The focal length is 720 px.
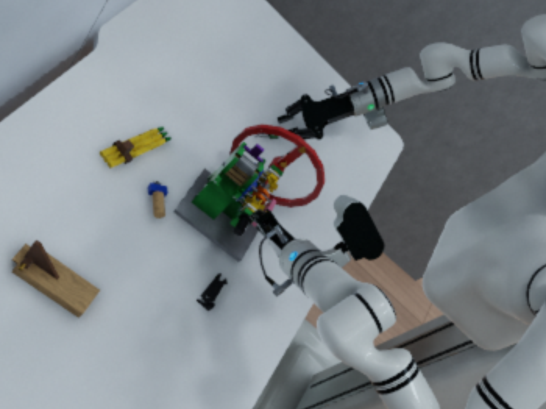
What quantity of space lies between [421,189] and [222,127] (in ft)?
3.521

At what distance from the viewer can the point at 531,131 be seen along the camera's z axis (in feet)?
6.540

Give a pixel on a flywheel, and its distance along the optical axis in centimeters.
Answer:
(301, 144), 122.0 centimeters

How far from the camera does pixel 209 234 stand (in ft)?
4.120

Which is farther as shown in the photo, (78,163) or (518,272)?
(78,163)

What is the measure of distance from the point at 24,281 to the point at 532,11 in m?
1.363

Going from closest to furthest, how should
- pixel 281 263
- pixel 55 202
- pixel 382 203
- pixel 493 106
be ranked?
pixel 281 263 < pixel 55 202 < pixel 493 106 < pixel 382 203

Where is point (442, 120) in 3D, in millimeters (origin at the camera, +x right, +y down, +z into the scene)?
(497, -245, 2098)

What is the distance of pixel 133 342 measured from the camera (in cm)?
110.7

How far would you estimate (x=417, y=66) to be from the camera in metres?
2.018

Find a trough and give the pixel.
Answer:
(52, 270)

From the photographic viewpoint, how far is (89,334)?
107.8cm

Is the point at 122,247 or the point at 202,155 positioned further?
the point at 202,155

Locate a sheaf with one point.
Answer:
(111, 156)

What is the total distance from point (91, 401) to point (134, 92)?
0.554 metres

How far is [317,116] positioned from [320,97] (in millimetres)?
173

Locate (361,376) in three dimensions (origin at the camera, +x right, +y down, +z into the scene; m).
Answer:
(0.184, 0.362, 1.483)

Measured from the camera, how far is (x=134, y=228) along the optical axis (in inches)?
47.16

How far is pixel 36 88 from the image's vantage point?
131.8 centimetres

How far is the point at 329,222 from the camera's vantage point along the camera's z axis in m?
1.439
